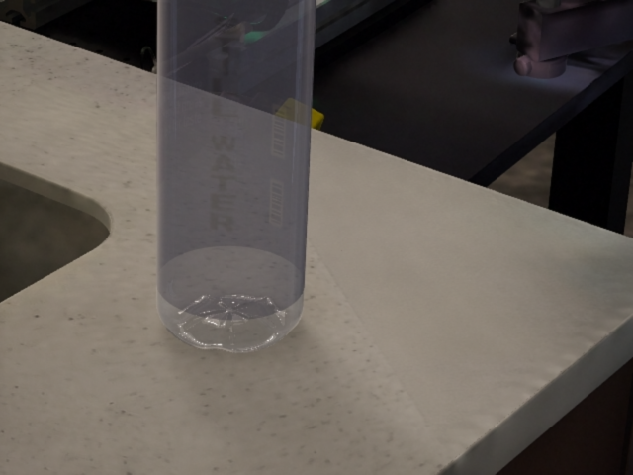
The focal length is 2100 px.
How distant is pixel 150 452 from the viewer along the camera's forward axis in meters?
0.939

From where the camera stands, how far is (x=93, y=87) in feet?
4.195

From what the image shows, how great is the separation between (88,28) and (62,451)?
0.795 metres

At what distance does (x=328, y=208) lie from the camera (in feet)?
3.780

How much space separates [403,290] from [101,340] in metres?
0.160

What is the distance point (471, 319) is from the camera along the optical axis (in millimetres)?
1053

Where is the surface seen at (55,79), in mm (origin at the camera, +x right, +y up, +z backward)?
(-159, 96, -1287)

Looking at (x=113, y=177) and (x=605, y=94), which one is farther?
(x=605, y=94)

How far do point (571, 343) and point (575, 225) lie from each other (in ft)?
0.412

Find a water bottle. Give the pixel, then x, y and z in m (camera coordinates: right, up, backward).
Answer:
(210, 235), at (-0.049, 0.001, -0.975)

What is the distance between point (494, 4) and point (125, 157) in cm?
67.2

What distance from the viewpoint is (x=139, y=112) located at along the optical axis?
1.250 meters

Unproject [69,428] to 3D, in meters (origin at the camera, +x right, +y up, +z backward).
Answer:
(-0.112, -0.087, -0.954)

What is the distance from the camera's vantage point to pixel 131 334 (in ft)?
3.370

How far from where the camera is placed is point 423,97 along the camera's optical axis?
1.624 m

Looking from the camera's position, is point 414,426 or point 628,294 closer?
point 414,426

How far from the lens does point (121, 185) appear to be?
1.166 metres

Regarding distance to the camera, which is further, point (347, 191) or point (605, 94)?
point (605, 94)
